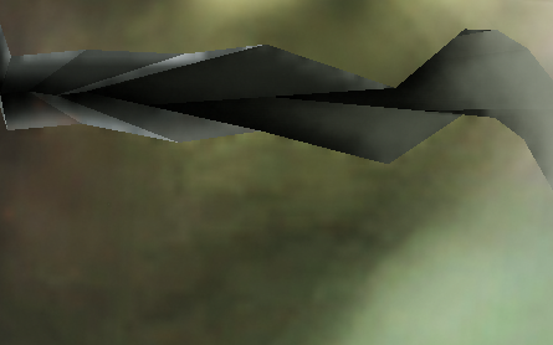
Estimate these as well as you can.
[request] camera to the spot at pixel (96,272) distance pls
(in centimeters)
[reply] About 6.8 cm from the camera.
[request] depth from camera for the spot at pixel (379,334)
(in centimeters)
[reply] It's about 7.0 cm away.
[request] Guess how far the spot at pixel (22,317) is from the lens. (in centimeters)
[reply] About 6.9 cm from the camera.
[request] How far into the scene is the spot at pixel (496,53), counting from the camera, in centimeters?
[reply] 6.9 cm or so.
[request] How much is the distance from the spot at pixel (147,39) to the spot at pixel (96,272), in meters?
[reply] Straight line: 0.012 m.
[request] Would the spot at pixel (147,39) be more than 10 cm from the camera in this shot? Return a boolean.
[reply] false
